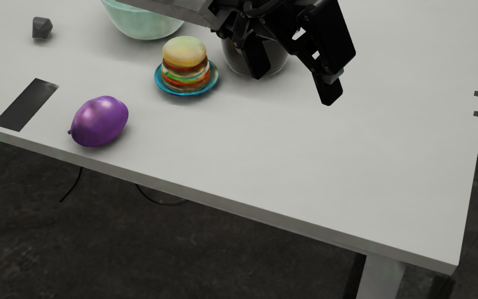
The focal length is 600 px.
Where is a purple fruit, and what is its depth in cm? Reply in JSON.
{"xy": [94, 114], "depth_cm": 78.9}
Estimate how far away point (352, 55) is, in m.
0.475
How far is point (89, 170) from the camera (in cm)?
184.9
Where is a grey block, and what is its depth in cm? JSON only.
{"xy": [42, 32], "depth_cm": 97.8}
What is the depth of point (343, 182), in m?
0.777
